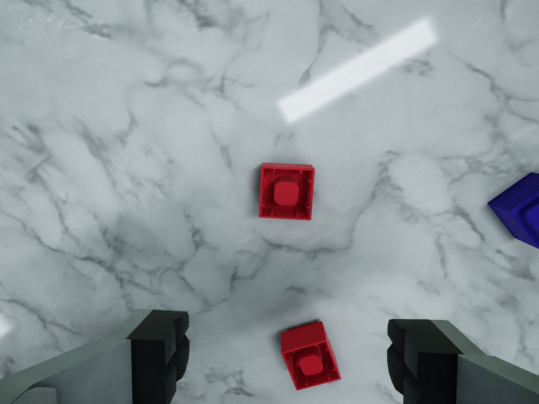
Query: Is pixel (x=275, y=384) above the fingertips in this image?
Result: No
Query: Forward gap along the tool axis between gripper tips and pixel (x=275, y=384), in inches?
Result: 5.2 in
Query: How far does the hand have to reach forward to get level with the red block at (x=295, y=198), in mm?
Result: 88 mm
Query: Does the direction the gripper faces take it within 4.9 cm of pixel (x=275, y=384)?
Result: No
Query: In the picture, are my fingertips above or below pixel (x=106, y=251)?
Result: Below
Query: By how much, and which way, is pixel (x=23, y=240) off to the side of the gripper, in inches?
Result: 7.7 in left
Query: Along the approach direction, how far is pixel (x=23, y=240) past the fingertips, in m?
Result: 0.114 m
